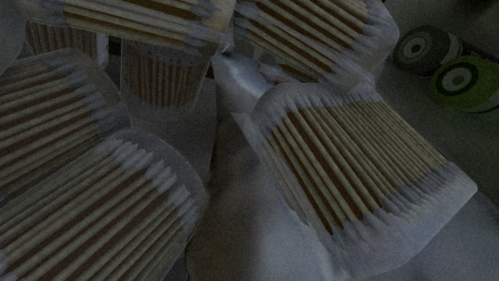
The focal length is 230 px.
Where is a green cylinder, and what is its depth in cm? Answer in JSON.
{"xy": [458, 80], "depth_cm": 19.8}
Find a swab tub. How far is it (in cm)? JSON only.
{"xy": [168, 98], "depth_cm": 14.9}
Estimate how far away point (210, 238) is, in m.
0.092
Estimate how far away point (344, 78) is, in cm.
11.0
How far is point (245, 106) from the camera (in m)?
0.134
